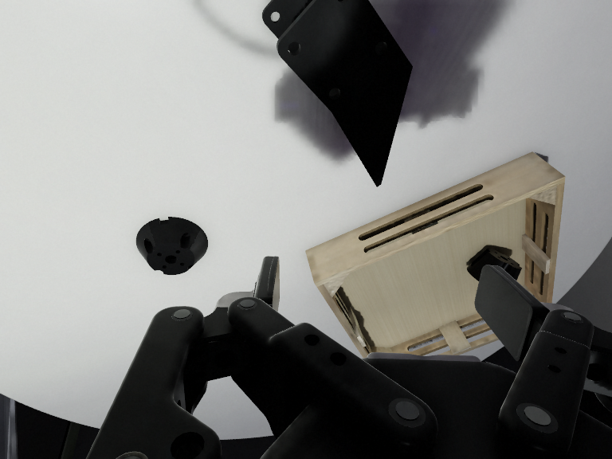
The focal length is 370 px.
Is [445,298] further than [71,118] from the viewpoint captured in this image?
Yes

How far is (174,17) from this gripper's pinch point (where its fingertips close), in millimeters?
233

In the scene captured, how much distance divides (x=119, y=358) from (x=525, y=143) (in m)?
0.578

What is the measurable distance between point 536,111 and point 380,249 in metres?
0.213

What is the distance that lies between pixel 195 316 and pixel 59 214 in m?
0.321

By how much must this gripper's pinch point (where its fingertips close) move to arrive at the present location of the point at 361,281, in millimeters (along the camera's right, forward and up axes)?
(44, 330, -53)

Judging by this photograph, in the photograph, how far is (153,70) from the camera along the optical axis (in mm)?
287

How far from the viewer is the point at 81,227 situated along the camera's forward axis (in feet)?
1.199

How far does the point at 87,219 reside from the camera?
36.1 cm

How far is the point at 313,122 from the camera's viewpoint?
34.0cm

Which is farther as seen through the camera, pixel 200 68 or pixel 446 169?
pixel 446 169

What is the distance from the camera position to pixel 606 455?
0.235 feet

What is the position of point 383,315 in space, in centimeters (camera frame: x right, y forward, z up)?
(11.8, 56.4, -13.1)

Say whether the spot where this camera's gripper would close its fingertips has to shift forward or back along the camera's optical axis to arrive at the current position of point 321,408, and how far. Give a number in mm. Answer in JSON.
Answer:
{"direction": "back", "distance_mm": 92}

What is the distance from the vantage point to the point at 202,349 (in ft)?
0.347

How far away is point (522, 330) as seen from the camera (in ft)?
0.418

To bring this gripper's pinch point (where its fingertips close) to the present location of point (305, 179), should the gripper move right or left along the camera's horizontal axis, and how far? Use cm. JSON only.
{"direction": "left", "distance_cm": 3.2}

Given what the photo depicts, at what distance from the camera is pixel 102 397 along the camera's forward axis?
1.855 ft

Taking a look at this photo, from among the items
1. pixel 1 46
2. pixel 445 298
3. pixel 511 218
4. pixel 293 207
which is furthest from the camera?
pixel 445 298

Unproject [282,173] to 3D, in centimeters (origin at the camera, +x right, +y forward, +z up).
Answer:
(-2.3, 36.9, 5.6)

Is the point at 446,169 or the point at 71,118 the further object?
the point at 446,169

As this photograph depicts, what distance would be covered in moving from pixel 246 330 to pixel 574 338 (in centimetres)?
9.2

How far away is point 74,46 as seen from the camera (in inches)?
10.52

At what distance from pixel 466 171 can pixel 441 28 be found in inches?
6.37

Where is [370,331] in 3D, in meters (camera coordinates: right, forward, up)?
(0.102, 0.586, -0.161)

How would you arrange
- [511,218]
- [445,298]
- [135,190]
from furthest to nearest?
1. [445,298]
2. [511,218]
3. [135,190]

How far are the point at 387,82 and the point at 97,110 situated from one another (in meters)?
0.228
